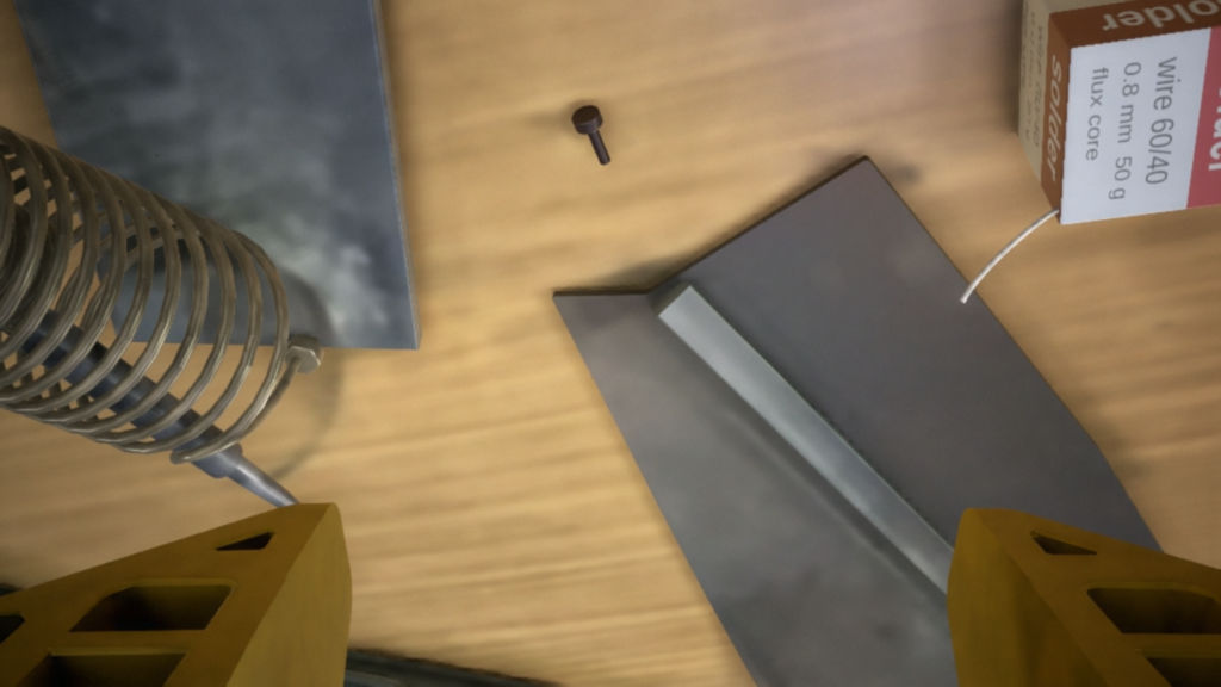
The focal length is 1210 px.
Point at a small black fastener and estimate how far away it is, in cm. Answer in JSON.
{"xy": [582, 119], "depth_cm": 24.0}
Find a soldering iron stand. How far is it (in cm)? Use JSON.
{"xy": [216, 142], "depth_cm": 24.3}
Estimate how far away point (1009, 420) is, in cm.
28.9
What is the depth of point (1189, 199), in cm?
21.4
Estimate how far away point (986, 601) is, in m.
0.118
